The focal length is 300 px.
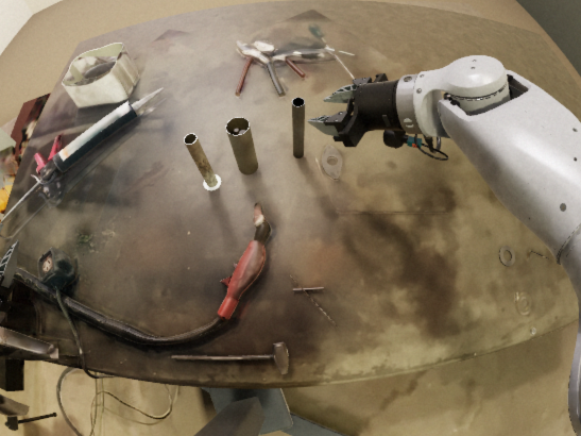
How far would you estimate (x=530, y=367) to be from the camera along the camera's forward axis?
1133 mm

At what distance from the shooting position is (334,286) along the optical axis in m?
0.516

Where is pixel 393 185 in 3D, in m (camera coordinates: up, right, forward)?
(0.065, 0.209, 0.587)

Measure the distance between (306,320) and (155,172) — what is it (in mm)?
438

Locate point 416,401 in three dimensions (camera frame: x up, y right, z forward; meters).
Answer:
(-0.846, 0.584, 1.133)

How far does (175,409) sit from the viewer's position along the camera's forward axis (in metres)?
1.133

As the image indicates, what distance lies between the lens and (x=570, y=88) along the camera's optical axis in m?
0.736

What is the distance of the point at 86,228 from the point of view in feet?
1.854

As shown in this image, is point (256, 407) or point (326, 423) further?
point (326, 423)

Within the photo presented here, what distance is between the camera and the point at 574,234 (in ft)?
0.470

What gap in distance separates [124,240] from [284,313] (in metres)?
0.351

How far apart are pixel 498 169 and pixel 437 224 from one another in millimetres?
368

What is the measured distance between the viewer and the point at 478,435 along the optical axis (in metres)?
1.028

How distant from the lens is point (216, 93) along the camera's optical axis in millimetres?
694

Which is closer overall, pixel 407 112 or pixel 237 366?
pixel 407 112

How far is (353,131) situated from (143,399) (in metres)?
1.469

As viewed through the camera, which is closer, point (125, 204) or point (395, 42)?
point (125, 204)

